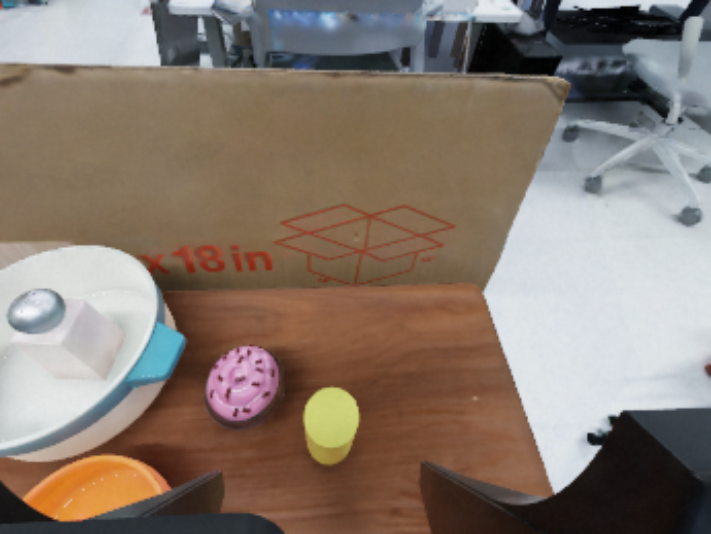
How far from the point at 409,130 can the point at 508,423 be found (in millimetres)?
218

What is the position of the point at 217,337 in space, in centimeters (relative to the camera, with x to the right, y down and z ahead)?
(-10.8, 5.2, 28.6)

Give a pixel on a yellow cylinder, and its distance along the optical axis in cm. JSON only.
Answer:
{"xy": [328, 417], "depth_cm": 20.4}

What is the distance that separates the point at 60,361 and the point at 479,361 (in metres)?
0.287

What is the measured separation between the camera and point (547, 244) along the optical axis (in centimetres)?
136.9

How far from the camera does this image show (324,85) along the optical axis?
22.2cm

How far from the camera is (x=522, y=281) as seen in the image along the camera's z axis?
126.4 cm

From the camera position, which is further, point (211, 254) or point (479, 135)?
point (211, 254)

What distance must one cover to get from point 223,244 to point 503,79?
0.826 ft

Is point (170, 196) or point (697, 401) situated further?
point (697, 401)

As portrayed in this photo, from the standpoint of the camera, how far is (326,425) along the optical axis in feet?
0.663

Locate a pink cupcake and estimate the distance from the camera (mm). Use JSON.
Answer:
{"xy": [242, 396], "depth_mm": 219}

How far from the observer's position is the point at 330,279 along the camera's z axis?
1.170ft

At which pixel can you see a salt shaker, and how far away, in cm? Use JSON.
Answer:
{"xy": [48, 330], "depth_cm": 21.3}

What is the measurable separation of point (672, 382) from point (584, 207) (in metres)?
0.704

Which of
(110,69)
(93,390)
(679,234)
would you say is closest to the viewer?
(110,69)

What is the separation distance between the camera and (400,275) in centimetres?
36.2

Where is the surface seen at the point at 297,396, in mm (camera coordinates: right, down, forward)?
(-42, 89, 267)

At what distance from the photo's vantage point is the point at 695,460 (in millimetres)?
44

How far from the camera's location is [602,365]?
111.8 centimetres
